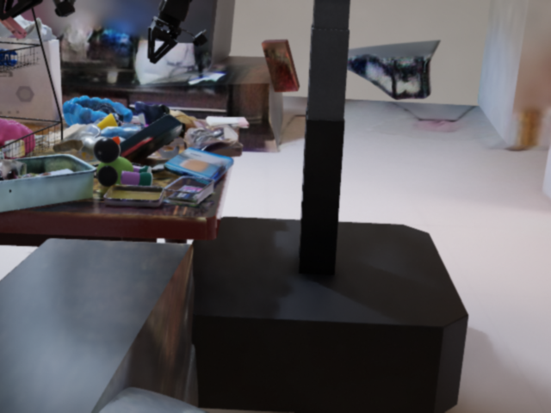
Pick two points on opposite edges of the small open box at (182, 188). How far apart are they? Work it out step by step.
True size ≈ 8.4 cm
Endpoints: (165, 187), (210, 192)
Size in the image = √((210 − 165)² + (192 − 187)²) = 45 px
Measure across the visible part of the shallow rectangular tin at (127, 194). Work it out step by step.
True size ≈ 10.3 cm
Endpoints: (105, 194), (164, 196)
Size in the image = √((164 − 105)² + (196 − 194)²) = 59 px
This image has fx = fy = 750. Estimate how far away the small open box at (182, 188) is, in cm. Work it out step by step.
Distance = focal length × true size / size in the image = 750 × 8.4 / 45 = 140.0 cm
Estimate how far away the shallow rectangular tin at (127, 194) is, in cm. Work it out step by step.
Distance = focal length × true size / size in the image = 750 × 10.3 / 59 = 130.9 cm
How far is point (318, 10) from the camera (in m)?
1.50
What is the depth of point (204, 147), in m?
1.62
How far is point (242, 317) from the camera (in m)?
1.46
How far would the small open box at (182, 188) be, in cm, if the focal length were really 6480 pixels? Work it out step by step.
Distance = focal length × true size / size in the image = 6480 × 8.4 / 45 = 1209.6 cm
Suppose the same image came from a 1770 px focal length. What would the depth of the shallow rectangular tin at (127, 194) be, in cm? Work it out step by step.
Distance = focal length × true size / size in the image = 1770 × 10.3 / 59 = 309.0 cm
